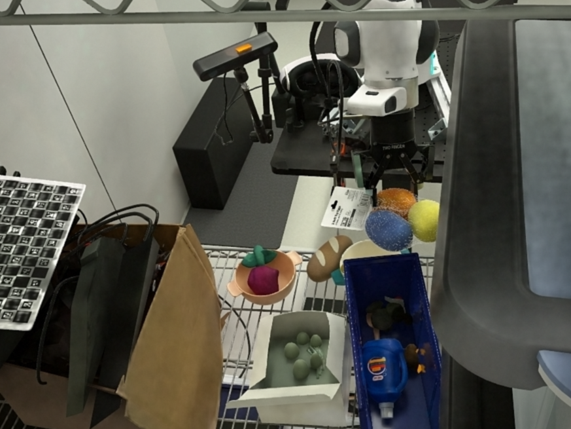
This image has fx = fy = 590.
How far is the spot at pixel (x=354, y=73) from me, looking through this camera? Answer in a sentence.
The spot at pixel (x=354, y=73) sits 141.4 cm from the camera.
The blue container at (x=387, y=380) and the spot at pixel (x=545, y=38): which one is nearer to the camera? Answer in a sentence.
Of the two, the blue container at (x=387, y=380) and the spot at pixel (x=545, y=38), the one nearest the camera is the spot at pixel (x=545, y=38).
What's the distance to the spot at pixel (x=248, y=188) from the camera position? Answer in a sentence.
The distance between the camera and the spot at pixel (x=248, y=188) comes out to 252.9 cm.
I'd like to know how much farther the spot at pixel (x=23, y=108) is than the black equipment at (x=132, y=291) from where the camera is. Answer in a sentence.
The front-to-back separation from the black equipment at (x=132, y=291) back to the spot at pixel (x=23, y=108) is 56.0 cm.
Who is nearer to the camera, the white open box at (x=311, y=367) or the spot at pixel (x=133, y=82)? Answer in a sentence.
Weighing the white open box at (x=311, y=367) against the spot at pixel (x=133, y=82) for camera distance, the nearer is the white open box at (x=311, y=367).
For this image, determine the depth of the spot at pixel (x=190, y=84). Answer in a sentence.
The distance between the lens and the spot at pixel (x=190, y=84) is 254.3 cm.
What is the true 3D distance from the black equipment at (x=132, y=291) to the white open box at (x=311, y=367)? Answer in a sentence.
The direct distance between the black equipment at (x=132, y=291) and the white open box at (x=311, y=367) works out to 30.6 cm.
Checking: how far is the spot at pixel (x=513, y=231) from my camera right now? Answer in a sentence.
The distance from the camera to the spot at pixel (x=513, y=231) is 45.0 cm.
